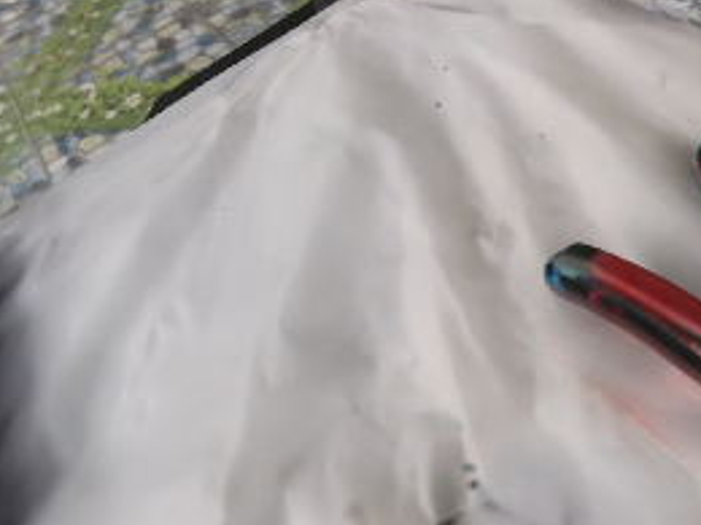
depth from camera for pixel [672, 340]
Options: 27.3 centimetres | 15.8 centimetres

15.8 centimetres

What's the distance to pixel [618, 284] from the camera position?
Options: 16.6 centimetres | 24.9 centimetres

16.6 centimetres

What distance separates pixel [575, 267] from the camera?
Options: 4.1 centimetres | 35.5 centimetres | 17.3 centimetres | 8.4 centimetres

17.3 centimetres

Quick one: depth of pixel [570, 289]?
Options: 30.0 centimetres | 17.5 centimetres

17.5 centimetres

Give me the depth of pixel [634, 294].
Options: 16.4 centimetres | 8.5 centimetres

16.4 centimetres

